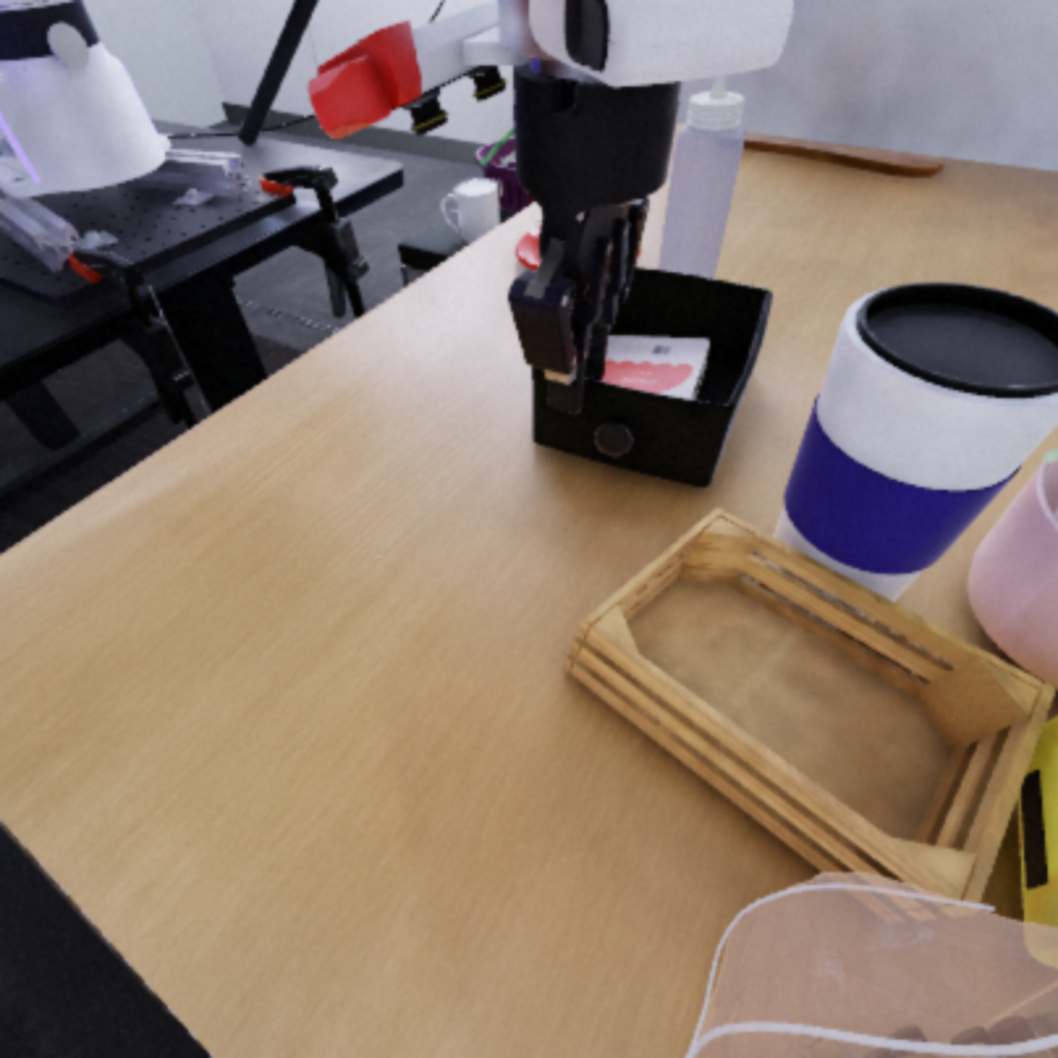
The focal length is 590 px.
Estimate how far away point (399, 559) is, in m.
0.377
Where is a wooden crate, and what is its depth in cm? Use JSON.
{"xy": [687, 669], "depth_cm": 31.3}
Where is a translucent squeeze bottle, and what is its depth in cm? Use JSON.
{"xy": [700, 200], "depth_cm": 45.9}
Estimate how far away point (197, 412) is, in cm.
167.5
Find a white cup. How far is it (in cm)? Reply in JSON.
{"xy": [857, 456], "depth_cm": 24.8}
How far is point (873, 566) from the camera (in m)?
0.278
